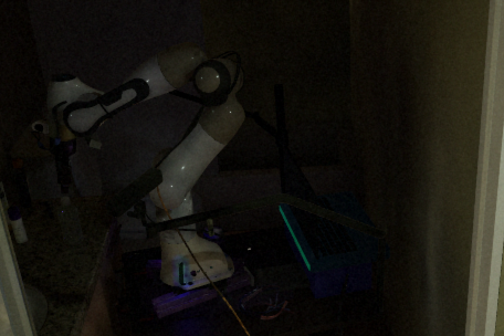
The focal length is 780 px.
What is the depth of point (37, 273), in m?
2.369
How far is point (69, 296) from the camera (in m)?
2.259
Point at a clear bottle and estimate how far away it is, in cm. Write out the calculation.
Position in the image: (75, 237)
Endpoints: (66, 205), (74, 245)
Apparent size = √((74 - 66)² + (245 - 205)²) = 41 px
True size ≈ 13.4 cm
Distance = focal length × true size / apparent size = 780 × 13.4 / 41 = 254.9 cm
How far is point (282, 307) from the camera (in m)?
2.310
